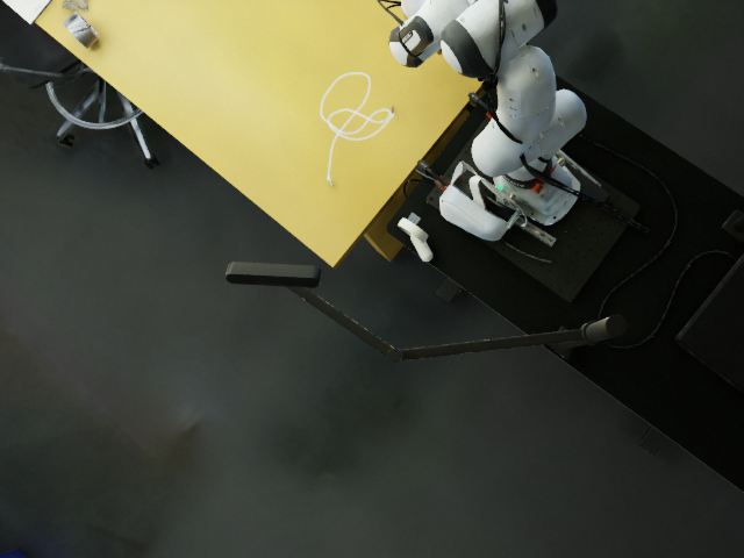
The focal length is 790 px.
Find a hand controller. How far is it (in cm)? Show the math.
Pixel: (414, 234)
Edges: (404, 218), (432, 257)
Apparent size = √((432 - 404)² + (257 - 218)²) = 48 px
Physical size ≈ 12.6 cm
Depth = focal length × physical size / apparent size = 790 × 12.6 / 48 = 207.4 cm
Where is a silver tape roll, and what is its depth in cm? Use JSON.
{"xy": [90, 38], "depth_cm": 220.6}
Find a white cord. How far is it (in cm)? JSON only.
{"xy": [338, 134], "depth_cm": 211.9}
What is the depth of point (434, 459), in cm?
296.4
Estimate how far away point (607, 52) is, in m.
3.051
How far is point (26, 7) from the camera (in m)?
2.299
